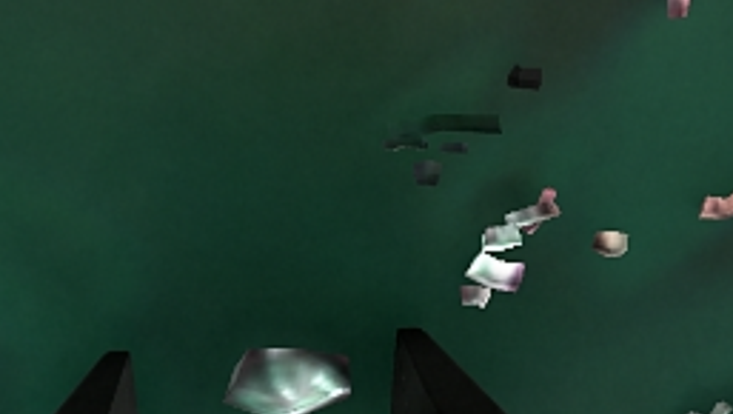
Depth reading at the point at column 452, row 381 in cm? 9.8
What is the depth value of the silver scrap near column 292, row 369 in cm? 11.3
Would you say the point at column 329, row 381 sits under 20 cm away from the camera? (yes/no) Yes.
